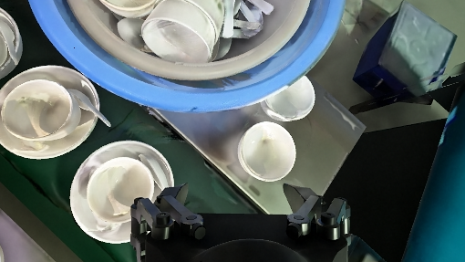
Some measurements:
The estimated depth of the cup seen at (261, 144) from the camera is 0.336 metres.
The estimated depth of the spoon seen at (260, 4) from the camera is 0.337 metres.
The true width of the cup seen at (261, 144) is 0.073 metres.
